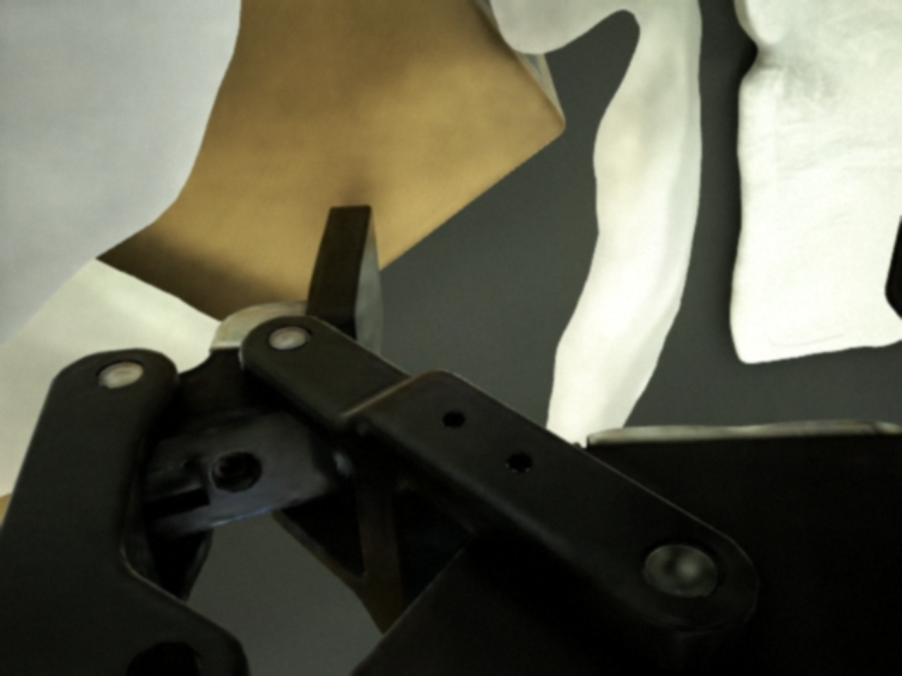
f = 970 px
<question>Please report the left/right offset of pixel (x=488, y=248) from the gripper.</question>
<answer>Left 8 mm.</answer>
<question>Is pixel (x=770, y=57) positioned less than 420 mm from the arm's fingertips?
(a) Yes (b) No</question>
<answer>a</answer>
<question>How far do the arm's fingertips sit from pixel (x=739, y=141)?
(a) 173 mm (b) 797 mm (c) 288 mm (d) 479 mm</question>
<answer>c</answer>
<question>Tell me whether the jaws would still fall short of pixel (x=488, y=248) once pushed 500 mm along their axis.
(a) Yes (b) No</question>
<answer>b</answer>
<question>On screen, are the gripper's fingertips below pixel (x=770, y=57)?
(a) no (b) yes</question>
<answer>b</answer>
